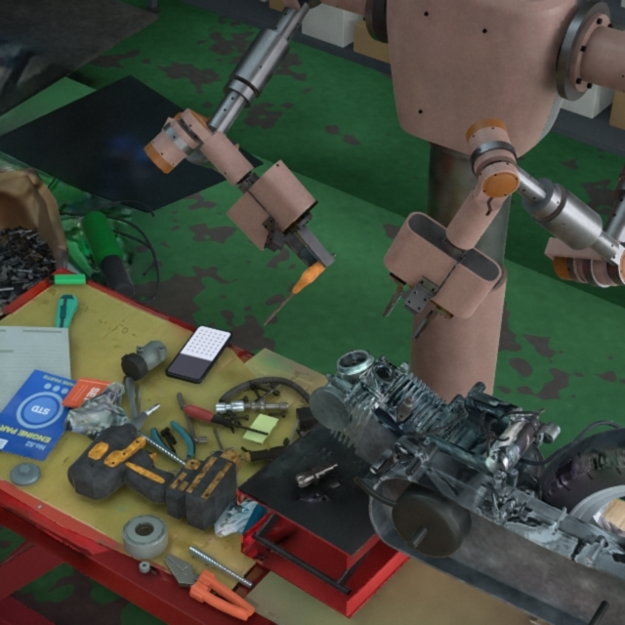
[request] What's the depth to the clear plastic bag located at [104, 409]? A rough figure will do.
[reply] 8 feet
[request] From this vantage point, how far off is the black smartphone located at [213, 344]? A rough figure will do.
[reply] 9 feet
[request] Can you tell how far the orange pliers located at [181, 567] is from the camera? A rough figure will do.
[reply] 7 feet
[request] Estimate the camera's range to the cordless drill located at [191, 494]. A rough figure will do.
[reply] 7 feet
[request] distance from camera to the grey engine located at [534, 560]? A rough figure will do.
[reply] 6 feet
